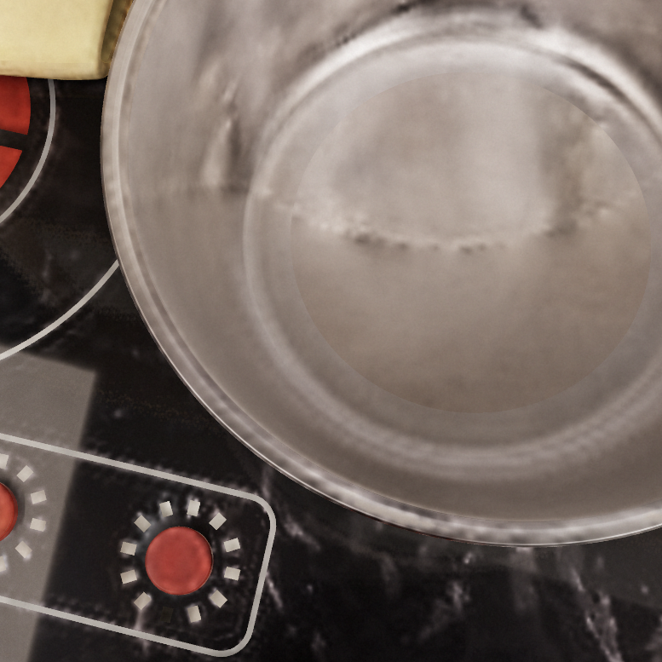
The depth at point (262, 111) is 8.0 inches.
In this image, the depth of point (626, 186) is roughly 7.9 inches.
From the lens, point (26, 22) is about 7.9 inches away.
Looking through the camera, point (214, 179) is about 7.7 inches away.
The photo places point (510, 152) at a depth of 8.0 inches.
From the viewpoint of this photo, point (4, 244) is 7.9 inches away.
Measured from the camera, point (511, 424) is 7.5 inches away.
